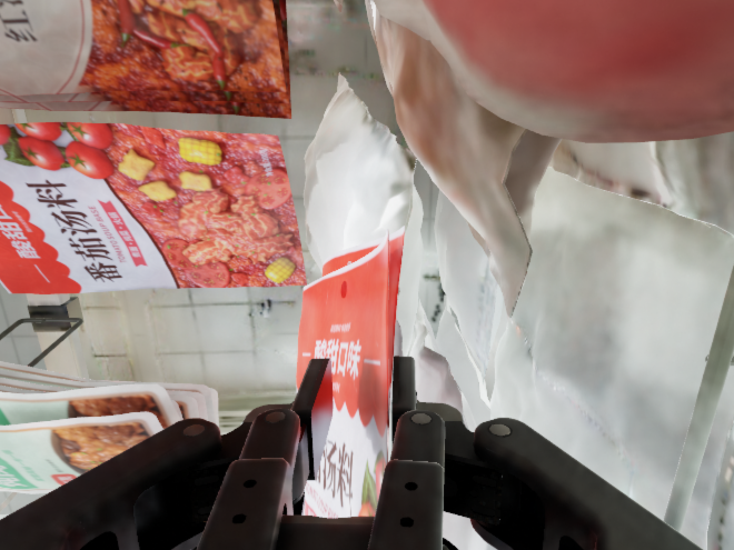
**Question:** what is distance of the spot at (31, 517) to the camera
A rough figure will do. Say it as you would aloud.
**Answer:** nine centimetres

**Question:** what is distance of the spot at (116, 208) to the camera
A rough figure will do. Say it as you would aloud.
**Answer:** thirty-two centimetres

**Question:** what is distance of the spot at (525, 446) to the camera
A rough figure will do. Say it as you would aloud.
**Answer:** ten centimetres

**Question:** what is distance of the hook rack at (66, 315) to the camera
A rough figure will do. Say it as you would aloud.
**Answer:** forty-five centimetres

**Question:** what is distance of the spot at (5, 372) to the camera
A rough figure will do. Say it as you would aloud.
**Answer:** thirty-one centimetres

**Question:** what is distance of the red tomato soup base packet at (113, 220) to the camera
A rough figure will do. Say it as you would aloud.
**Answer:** thirty-three centimetres

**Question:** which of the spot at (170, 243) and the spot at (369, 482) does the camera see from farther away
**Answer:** the spot at (170, 243)

